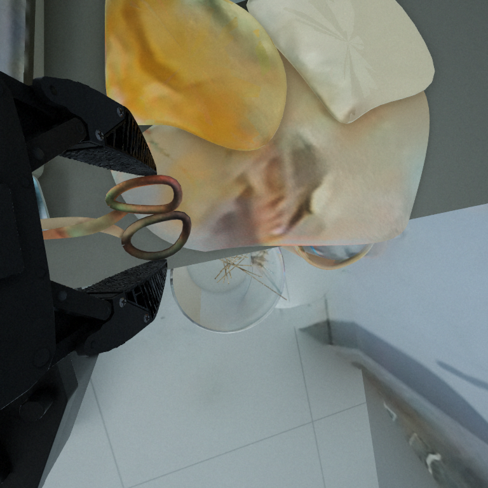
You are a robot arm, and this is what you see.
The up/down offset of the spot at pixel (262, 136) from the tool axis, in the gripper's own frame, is 3.0 in up.
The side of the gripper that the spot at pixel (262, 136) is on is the right.
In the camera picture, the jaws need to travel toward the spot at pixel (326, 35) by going up.
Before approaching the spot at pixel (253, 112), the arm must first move 2.5 in right and 3.8 in up.
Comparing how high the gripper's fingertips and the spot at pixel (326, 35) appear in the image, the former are lower.
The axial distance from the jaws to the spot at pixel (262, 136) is 3.2 in.
